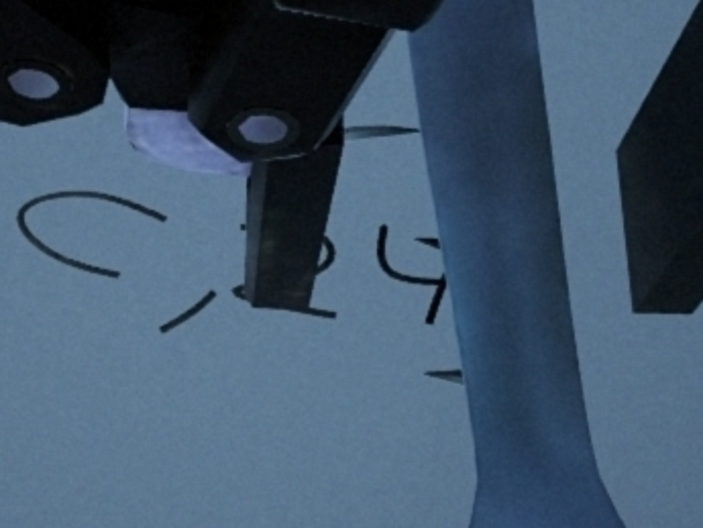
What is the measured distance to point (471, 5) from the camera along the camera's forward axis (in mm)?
203

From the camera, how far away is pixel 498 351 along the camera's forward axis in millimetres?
165

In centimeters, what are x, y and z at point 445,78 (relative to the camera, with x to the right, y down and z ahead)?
(1.2, -2.3, 19.3)

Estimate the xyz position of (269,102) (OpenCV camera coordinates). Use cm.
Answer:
(-0.7, -1.3, 12.2)

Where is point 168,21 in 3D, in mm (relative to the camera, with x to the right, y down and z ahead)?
(-14, -19, 120)

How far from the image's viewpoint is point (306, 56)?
115 millimetres

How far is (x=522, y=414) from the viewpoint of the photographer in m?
0.16

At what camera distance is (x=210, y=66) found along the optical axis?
119 mm

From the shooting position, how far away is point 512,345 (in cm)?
16.5

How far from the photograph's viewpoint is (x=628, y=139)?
174mm

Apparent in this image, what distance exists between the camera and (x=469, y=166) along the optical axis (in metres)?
0.18

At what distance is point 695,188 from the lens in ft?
0.50
